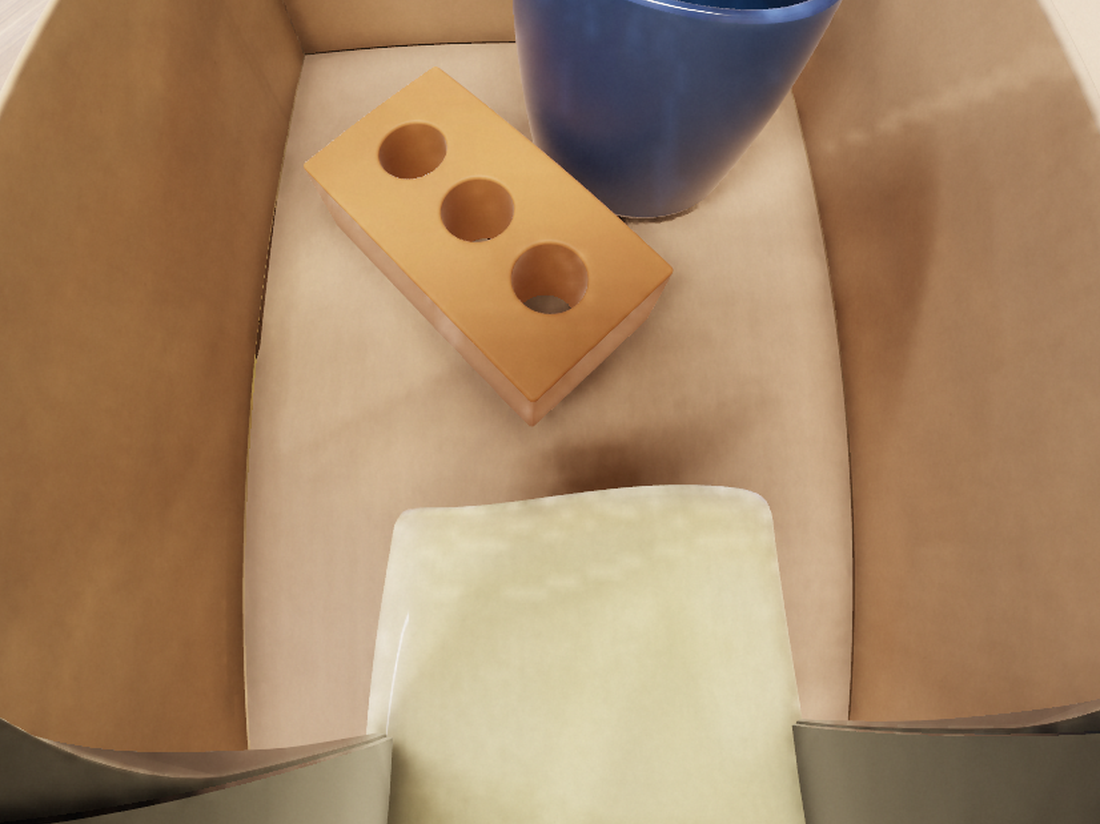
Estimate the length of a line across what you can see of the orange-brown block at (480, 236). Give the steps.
True size: about 5.9 cm
Edge pixels: (411, 303), (556, 163)
Size in the image = sqrt((556 - 411)^2 + (303 - 163)^2) = 202 px
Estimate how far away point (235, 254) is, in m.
0.181
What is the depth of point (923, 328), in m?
0.150
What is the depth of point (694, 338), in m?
0.201
